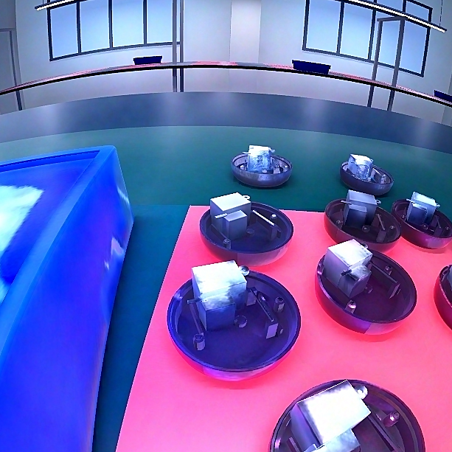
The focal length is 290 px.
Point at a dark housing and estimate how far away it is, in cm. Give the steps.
Location: (261, 231)
Edges: (202, 214), (286, 251)
Span in the image = √((286 − 202)² + (251 − 214)²) = 92 px
True span ≈ 6.5 cm
Distance from the camera = focal length × true span / span in the image = 290 × 6.5 / 92 = 20.5 cm
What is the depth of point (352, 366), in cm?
12.9
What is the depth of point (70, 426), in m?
0.08
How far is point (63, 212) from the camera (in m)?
0.12
